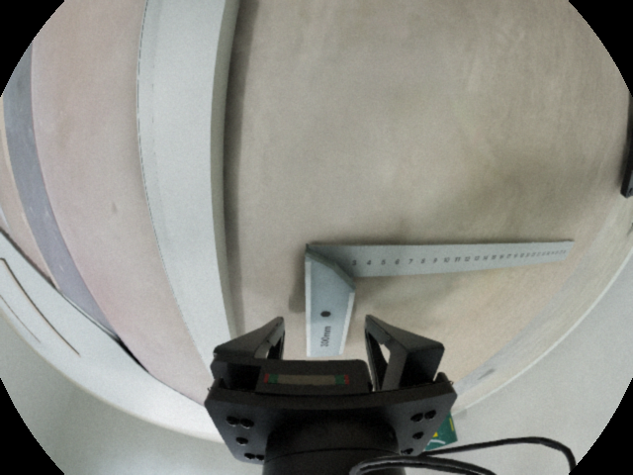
### how much to move the arm left or right and up or down so it lines up with the spot at (334, 344)
Use inches.
The gripper is lined up with the spot at (334, 344) once it moves 0.4 inches right and 1.5 inches down.

### What distance lies between the spot at (185, 339) and the tips of the gripper? Use inches.
From the end effector fingertips to the spot at (185, 339) it is 6.7 inches.

### Is the spot at (175, 308) located at the right of the gripper, in this picture?
no

### In the approach direction, what's the distance between the fingertips and the spot at (175, 308)? Use inches.
The gripper's remaining advance to be level with the spot at (175, 308) is 0.6 inches.

### How much distance separates the camera from the spot at (334, 344)? Use inches.
The estimated depth of the spot at (334, 344) from the camera is 8.0 inches.

